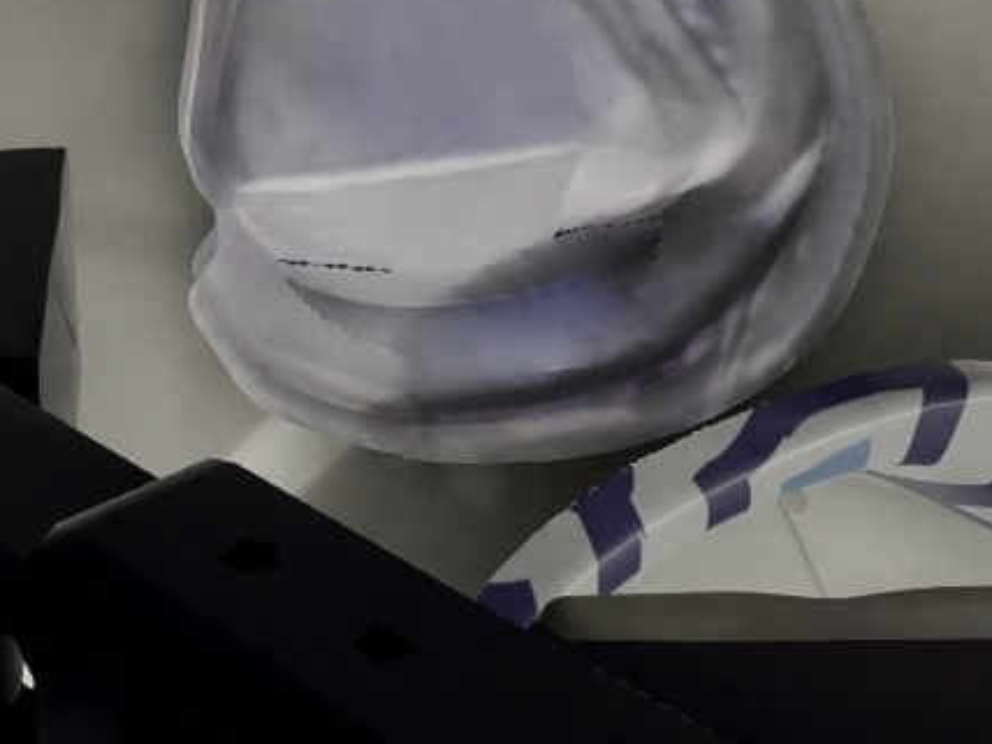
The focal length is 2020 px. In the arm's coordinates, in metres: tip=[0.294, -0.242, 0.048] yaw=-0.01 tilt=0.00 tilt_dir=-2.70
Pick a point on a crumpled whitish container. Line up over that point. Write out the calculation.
Crumpled whitish container: at (332, 52)
Where the gripper would land: (520, 69)
Offset right in the picture ≈ -0.018 m
Offset up in the picture ≈ 0.001 m
Picture right, in the arm's axes = (cos(yaw), sin(yaw)) = (cos(-0.01), sin(-0.01)) = (1.000, -0.010)
Picture up, in the arm's axes = (-sin(yaw), cos(yaw)) = (0.010, 1.000)
Move = offset right · picture right + offset up · picture up = -0.018 · (1.000, -0.010) + 0.001 · (0.010, 1.000) = (-0.018, 0.001) m
Goal = tip + move = (0.294, -0.242) + (-0.018, 0.001) = (0.276, -0.241) m
Distance to move = √((-0.018)² + 0.001²) = 0.018 m
Lined up to begin with (within 0.02 m)? 0.018 < 0.02, so yes
